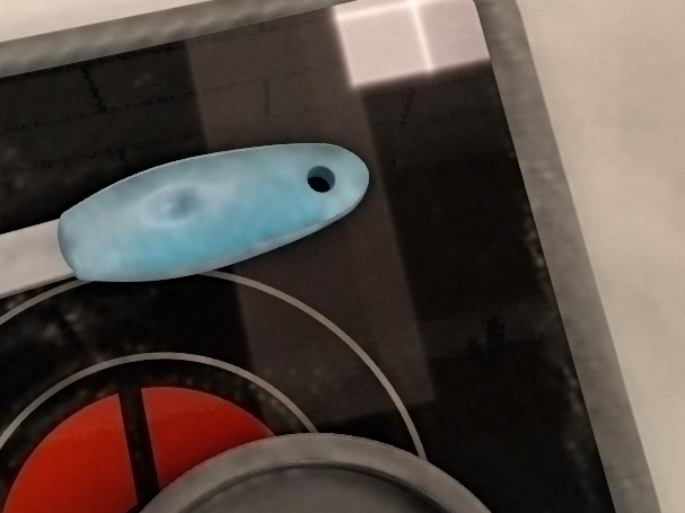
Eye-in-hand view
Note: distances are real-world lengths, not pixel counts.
- pixel <528, 500> to pixel <658, 507> straight line: 2.2 cm
- pixel <96, 294> depth from viewpoint: 20.9 cm
- Distance (pixel <565, 229>, pixel <472, 364>): 2.9 cm
